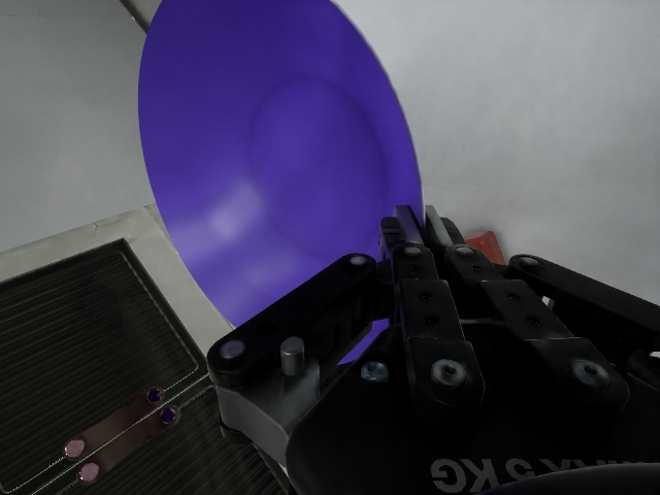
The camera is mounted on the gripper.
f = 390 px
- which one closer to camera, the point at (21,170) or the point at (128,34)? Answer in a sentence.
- The point at (21,170) is closest.
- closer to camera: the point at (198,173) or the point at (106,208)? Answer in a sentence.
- The point at (198,173) is nearer.
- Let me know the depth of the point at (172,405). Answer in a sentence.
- It's roughly 16.0 inches from the lens.
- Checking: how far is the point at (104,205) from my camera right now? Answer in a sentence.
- The camera is 31.9 inches from the point at (104,205).
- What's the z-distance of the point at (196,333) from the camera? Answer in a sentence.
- The depth is 18.0 inches.
